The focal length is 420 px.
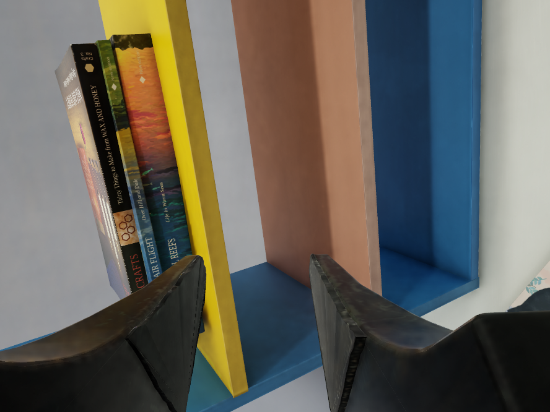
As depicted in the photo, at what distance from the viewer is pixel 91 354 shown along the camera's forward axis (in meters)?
0.068

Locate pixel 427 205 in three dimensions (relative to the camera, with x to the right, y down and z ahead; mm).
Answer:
(165, -1, 453)

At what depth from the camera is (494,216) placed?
1.307 ft

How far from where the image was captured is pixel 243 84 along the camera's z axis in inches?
18.68

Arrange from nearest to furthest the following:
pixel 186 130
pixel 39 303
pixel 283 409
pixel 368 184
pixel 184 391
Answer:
pixel 184 391 → pixel 186 130 → pixel 368 184 → pixel 39 303 → pixel 283 409

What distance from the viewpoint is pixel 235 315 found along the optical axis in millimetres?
294

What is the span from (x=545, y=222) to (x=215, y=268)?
28.4cm

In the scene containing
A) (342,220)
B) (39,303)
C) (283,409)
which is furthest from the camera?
(283,409)

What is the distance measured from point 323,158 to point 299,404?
0.526 metres

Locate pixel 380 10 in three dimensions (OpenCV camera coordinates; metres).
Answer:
(0.113, -0.208, 0.446)

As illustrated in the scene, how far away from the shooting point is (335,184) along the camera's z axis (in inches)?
14.32

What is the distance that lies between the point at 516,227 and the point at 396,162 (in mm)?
146

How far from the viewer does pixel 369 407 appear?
79 mm

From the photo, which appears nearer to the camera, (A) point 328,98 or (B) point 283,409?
(A) point 328,98

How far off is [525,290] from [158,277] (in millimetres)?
351

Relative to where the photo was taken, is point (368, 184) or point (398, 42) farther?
point (398, 42)

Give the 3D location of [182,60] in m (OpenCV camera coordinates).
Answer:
(-0.053, -0.084, 0.246)

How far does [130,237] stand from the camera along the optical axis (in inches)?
11.32

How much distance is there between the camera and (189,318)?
0.127 metres

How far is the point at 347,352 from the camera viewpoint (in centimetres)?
8.6

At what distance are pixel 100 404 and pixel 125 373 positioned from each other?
11 mm

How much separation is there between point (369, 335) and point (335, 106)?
28.5cm

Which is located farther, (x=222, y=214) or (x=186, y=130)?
(x=222, y=214)
